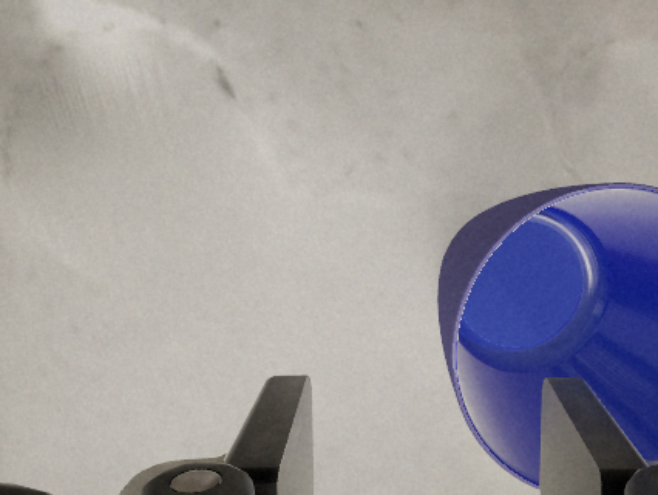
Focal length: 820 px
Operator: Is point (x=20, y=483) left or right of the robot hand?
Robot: Left.
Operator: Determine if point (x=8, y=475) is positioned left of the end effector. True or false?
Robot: True.
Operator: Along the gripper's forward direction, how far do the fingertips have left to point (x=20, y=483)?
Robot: Approximately 11.5 centimeters.
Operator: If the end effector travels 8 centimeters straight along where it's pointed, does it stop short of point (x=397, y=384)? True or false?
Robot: True.
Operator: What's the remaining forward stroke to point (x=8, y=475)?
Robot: Approximately 11.5 centimeters.
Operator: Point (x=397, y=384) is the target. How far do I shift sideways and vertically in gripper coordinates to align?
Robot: 0.4 centimeters to the left / 3.8 centimeters down.
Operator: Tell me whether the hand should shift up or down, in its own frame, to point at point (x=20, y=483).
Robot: Down.
